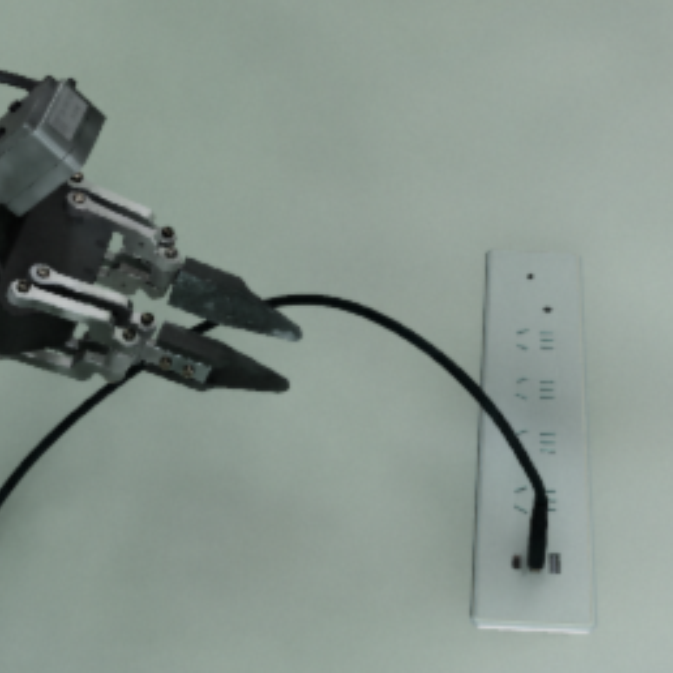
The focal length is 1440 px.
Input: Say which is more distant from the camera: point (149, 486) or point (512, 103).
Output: Point (512, 103).
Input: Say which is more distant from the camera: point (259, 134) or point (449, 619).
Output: Point (259, 134).
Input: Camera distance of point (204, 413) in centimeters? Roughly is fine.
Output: 80 cm.
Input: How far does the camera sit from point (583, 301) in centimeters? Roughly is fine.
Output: 86 cm.
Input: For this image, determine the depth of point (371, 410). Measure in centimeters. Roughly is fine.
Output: 80 cm.
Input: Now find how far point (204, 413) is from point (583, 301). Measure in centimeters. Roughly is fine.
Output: 24 cm.
